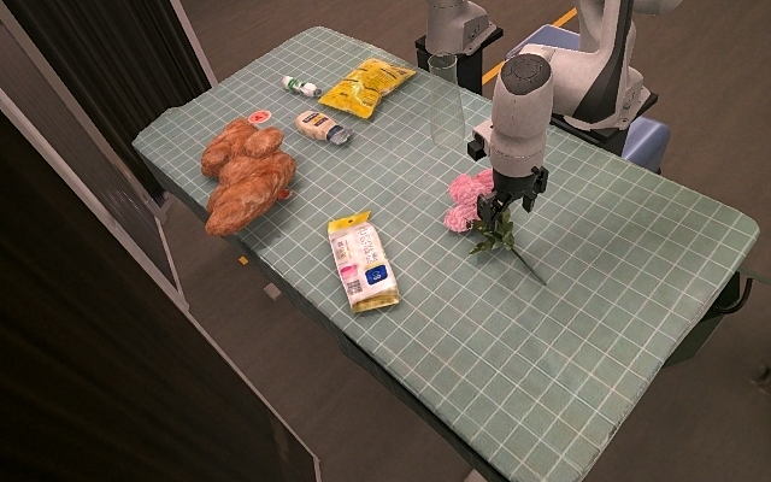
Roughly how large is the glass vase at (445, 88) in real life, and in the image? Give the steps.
True size ≈ 23.2 cm
Edge pixels: (444, 51), (448, 150)
Size in the image = sqrt((448 - 444)^2 + (150 - 51)^2) = 99 px
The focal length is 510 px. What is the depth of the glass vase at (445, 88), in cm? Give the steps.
Distance = focal length * true size / size in the image = 510 * 23.2 / 99 = 119.5 cm
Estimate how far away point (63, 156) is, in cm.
145.9
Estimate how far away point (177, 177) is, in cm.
135.9
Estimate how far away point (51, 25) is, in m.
1.696
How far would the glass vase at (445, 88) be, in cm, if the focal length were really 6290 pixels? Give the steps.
Distance = focal length * true size / size in the image = 6290 * 23.2 / 99 = 1474.0 cm
